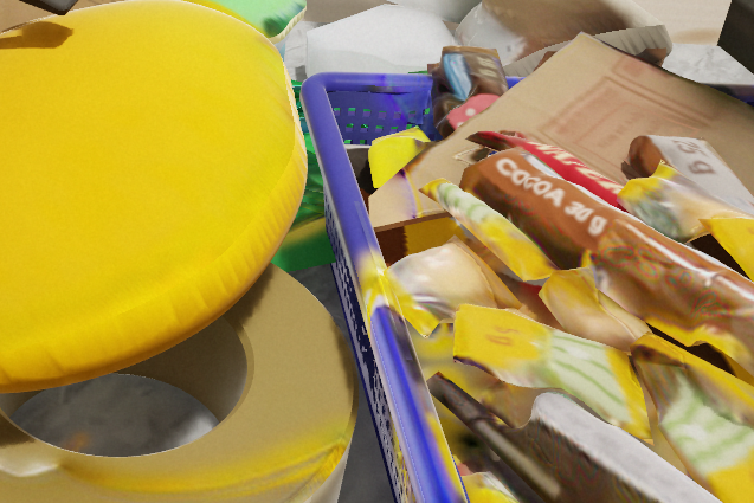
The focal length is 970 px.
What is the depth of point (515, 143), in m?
0.335
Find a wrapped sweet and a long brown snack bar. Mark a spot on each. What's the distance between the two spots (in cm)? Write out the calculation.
Wrapped sweet: pixel (489, 343), depth ≈ 25.6 cm
Long brown snack bar: pixel (720, 316), depth ≈ 24.6 cm
Difference in the image plane ≈ 5.6 cm
Depth difference = 25.6 - 24.6 = 1.0 cm
Distance = √(difference in the image plane² + depth difference²) = √(5.6² + 1.0²) = 5.7 cm
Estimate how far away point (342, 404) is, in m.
0.286
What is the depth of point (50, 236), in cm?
24.8
